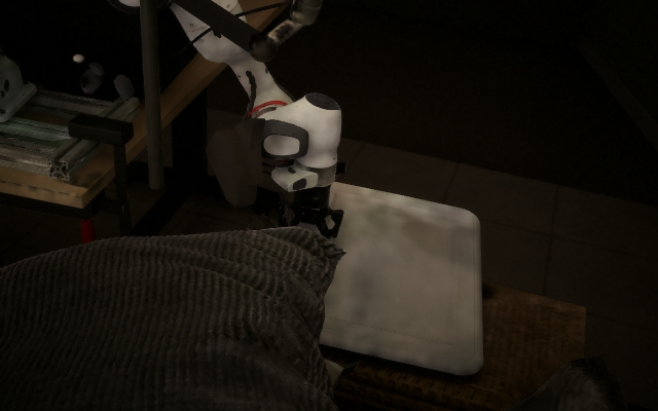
Q: Work out whether pixel (226, 209) or pixel (123, 21) is the more distant one.
A: Pixel (226, 209).
Q: Work out whether pixel (90, 182) or pixel (461, 223) is the more distant one.
A: Pixel (461, 223).
Q: How much distance separates the camera from pixel (39, 59)?
A: 1.47 meters.
Q: How much distance separates the camera from pixel (276, 156)?
A: 1.43 meters.
Q: Tell me the distance from the camera to pixel (362, 319).
A: 1.43 meters.
